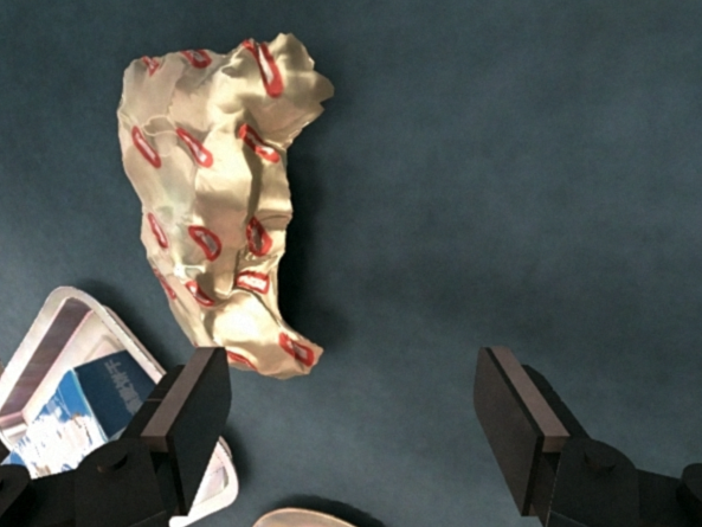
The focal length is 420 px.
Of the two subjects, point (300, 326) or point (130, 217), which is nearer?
point (300, 326)

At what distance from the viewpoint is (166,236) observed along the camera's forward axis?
178mm

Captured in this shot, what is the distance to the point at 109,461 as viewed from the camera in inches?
2.87

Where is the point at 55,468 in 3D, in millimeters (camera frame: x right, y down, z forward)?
(-206, 143, 286)

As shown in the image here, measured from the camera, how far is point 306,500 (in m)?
0.269

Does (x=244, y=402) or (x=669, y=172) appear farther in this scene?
(x=244, y=402)

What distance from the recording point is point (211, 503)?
0.282 metres

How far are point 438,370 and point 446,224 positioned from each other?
7.2 cm

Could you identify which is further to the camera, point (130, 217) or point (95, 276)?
point (95, 276)

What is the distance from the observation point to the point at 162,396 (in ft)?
0.328

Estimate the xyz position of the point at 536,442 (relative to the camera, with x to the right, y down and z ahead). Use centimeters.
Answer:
(3.7, 3.6, 8.3)

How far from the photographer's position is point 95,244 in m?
0.265

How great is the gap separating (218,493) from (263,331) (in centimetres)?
16.0

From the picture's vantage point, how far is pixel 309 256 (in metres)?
0.206

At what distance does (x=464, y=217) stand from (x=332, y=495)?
0.638 feet

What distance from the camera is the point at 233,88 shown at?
0.492 feet

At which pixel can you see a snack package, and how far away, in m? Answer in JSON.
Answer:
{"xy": [205, 222], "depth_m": 0.169}

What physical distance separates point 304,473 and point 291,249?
0.488 ft
